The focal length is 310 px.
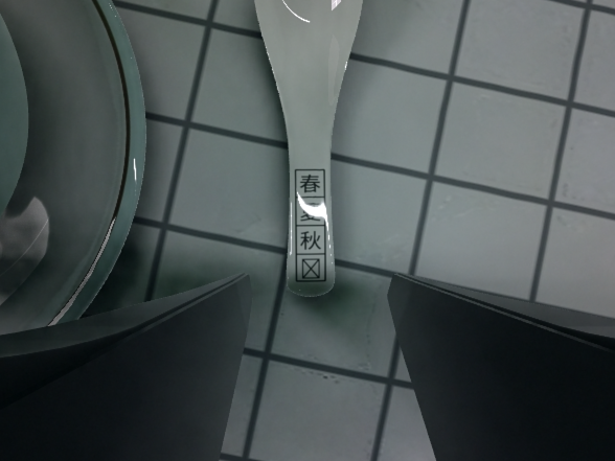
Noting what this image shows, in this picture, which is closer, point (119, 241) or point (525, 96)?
point (119, 241)

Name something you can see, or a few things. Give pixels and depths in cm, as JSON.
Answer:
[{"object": "white spoon", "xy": [304, 39], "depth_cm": 11.6}]

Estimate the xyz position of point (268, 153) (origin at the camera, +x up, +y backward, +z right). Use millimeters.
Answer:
(29, -117, -15)

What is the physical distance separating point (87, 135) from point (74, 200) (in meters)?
0.02

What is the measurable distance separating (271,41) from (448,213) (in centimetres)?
9.0

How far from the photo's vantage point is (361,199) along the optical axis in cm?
11.8

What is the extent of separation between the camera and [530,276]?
0.390ft

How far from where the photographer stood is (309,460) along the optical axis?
0.12 metres

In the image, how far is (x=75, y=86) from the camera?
0.351 ft

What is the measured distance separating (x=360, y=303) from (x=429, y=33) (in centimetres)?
10.7

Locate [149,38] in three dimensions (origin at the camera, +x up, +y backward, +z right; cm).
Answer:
(7.3, -11.7, -6.0)

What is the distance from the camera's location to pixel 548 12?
0.12 metres

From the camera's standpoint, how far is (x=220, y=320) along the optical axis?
6.7 centimetres

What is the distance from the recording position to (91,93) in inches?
4.14

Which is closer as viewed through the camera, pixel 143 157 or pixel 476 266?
pixel 143 157

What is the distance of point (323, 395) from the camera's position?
0.12 m

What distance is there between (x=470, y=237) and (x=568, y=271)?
4.0 centimetres

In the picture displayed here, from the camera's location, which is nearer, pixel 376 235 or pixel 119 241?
pixel 119 241
